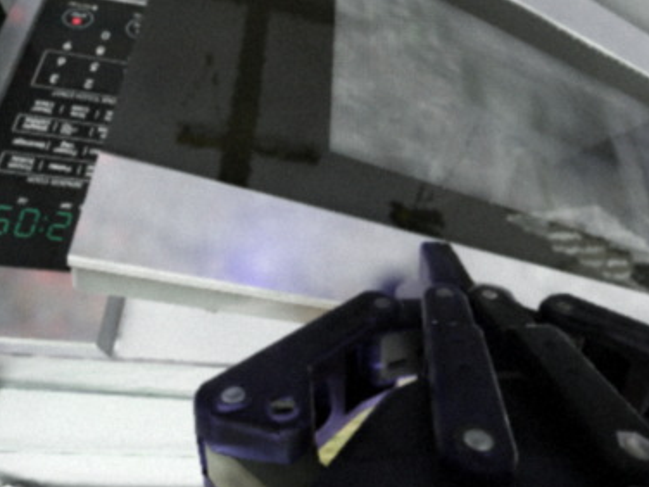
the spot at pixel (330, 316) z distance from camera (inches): 4.6
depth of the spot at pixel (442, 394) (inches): 3.3
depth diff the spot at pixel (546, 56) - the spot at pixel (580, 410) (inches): 8.9
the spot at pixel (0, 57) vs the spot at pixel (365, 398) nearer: spot at pixel (365, 398)
